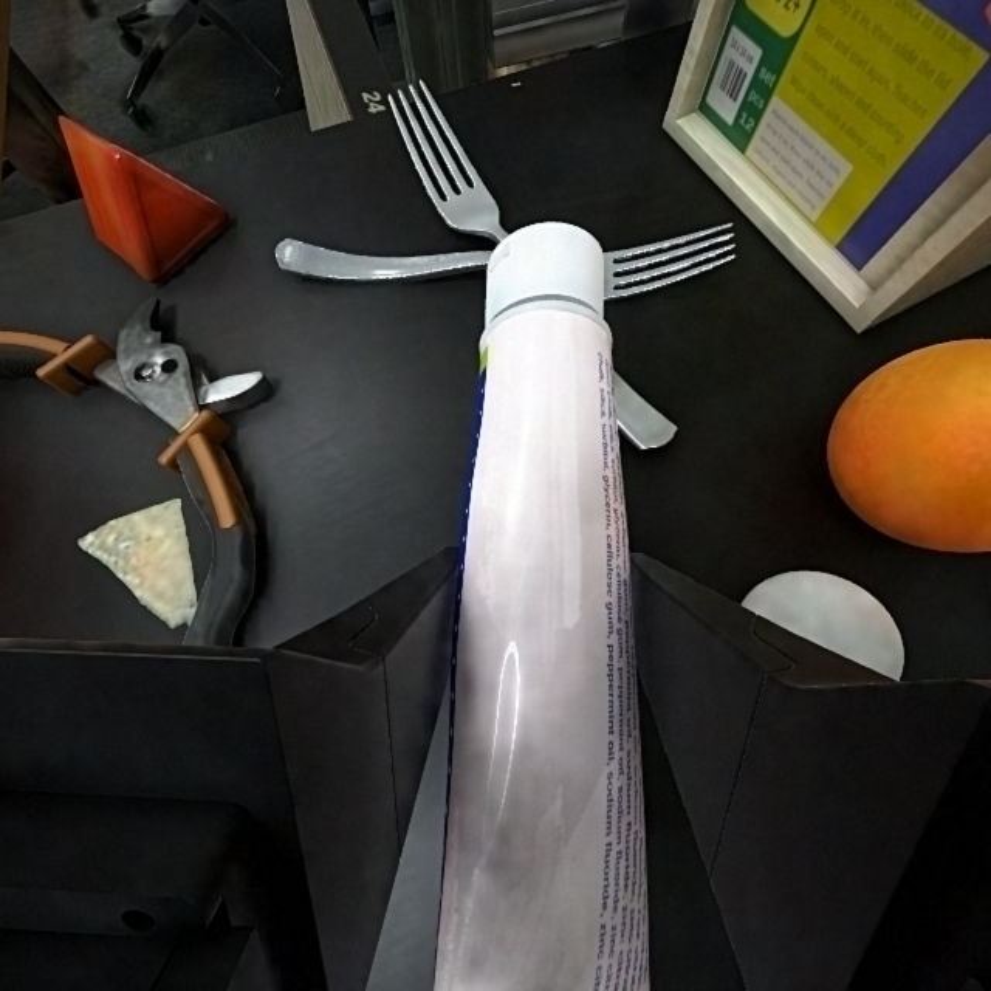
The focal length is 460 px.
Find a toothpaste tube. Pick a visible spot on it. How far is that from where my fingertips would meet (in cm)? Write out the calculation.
Where the fingertips would meet: pixel (536, 571), depth ≈ 10.9 cm
Toothpaste tube: pixel (565, 858), depth ≈ 7.3 cm
Ahead = object depth - fingertip depth = 7.3 - 10.9 = -3.6 cm
Right of the fingertips ≈ 0.2 cm
Down from the fingertips ≈ 4.0 cm
Straight-line distance = √(ahead² + right² + down²) = √((-3.6)² + 0.2² + 4.0²) = 5.4 cm
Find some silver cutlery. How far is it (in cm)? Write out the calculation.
Location: (361, 267)
Opposite edges: (275, 258), (479, 270)
Size in pixels = √((479 - 275)² + (270 - 258)²) = 204 px
Actual size ≈ 8.7 cm
Distance from the camera = focal length × actual size / size in pixels = 460 × 8.7 / 204 = 19.6 cm
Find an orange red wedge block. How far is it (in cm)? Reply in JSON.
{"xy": [161, 209], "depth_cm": 19.2}
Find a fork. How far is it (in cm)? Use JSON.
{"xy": [474, 212], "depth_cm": 20.5}
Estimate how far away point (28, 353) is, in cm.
18.2
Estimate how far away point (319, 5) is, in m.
0.405
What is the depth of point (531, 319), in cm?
10.0
